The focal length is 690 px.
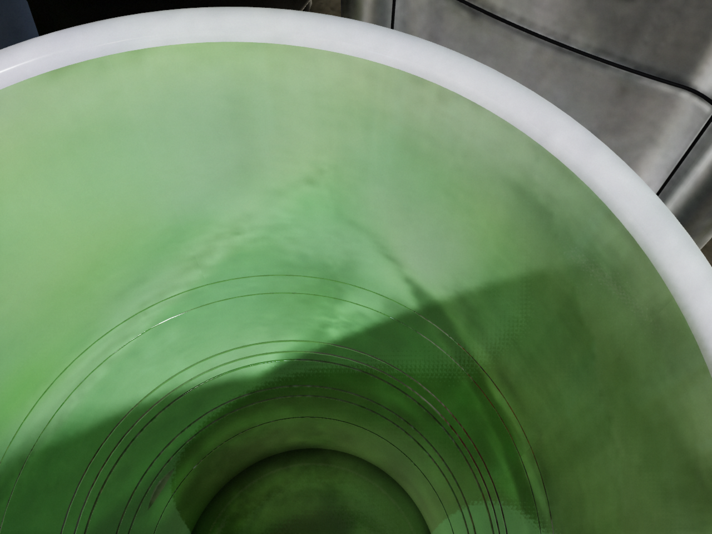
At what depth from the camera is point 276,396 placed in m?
0.154

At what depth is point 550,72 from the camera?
20.7 centimetres

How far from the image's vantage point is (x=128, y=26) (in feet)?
0.214

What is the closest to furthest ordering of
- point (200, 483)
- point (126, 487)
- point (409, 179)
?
point (409, 179) < point (126, 487) < point (200, 483)

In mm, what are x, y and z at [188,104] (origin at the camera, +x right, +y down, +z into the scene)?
(-18, -17, 74)

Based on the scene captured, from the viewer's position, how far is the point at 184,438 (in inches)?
5.82

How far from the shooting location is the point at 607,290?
6.3 centimetres

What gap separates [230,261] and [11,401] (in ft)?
0.115

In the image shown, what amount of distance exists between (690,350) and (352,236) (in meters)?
0.050

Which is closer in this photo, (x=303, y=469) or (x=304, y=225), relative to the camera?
(x=304, y=225)

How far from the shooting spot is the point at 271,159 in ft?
0.271

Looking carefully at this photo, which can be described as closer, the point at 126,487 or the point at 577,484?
the point at 577,484

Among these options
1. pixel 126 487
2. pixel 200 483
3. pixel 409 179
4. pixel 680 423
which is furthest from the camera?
pixel 200 483

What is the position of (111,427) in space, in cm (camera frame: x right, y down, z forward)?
(-4.3, 2.8, 12.1)

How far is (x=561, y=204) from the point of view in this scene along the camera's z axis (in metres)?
0.063

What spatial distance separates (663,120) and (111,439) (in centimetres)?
17.1

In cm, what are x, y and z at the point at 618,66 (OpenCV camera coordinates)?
(7.3, -5.6, 19.2)

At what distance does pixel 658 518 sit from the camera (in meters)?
0.060

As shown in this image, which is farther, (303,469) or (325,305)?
(303,469)

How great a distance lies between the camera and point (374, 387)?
0.141 metres

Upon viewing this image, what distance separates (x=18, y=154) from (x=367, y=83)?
36 mm

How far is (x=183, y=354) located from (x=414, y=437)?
55mm

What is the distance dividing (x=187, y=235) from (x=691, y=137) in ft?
0.530
